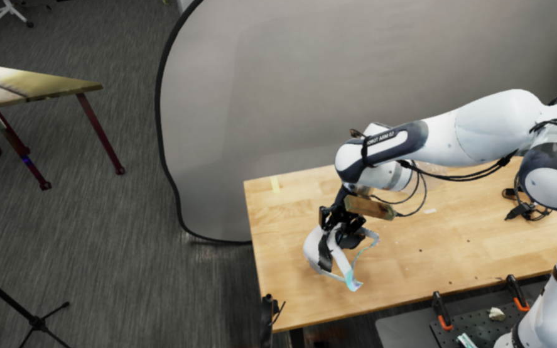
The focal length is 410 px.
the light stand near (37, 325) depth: 1.85 metres
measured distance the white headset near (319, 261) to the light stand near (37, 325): 1.45 metres
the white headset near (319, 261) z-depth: 1.14 metres
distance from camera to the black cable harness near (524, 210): 1.30 metres
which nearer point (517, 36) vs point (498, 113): point (498, 113)
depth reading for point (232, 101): 1.69 metres
